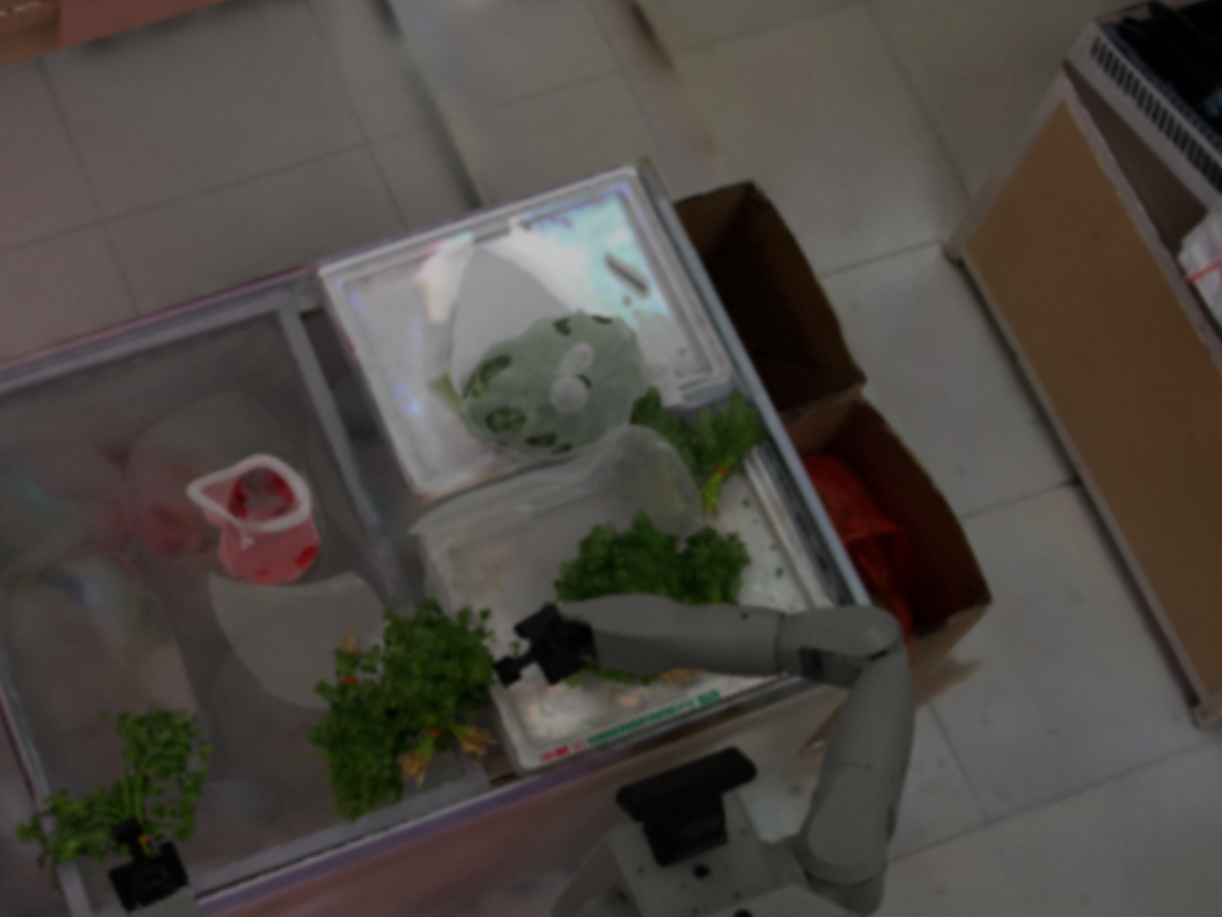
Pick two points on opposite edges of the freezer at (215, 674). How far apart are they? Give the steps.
Physical size ≈ 92.4 cm
Edges: (96, 353), (286, 864)
Apparent size = √((286 − 96)² + (864 − 353)²) = 545 px
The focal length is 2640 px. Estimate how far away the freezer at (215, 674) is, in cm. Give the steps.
Distance = focal length × physical size / apparent size = 2640 × 92.4 / 545 = 447.6 cm
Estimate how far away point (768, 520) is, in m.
4.411
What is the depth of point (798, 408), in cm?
470.9
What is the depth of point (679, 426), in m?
4.402
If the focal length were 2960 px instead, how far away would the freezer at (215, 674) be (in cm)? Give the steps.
Distance = focal length × physical size / apparent size = 2960 × 92.4 / 545 = 501.8 cm
